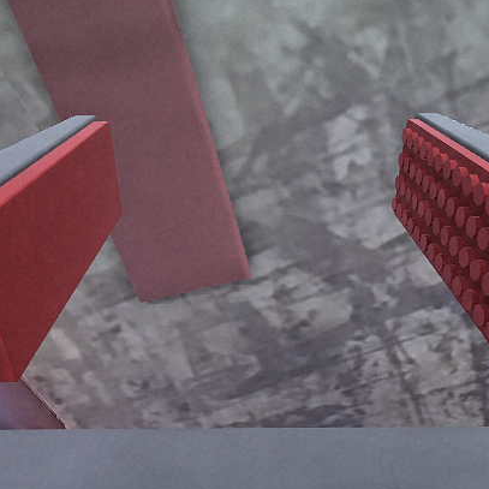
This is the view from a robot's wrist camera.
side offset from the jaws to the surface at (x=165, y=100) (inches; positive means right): -1.6
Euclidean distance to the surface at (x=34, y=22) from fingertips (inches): 6.1
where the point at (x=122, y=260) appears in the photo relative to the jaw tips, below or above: below
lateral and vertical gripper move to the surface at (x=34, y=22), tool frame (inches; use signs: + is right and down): (-3.7, -1.1)
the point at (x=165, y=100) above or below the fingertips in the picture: above
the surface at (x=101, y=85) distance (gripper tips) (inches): 5.5
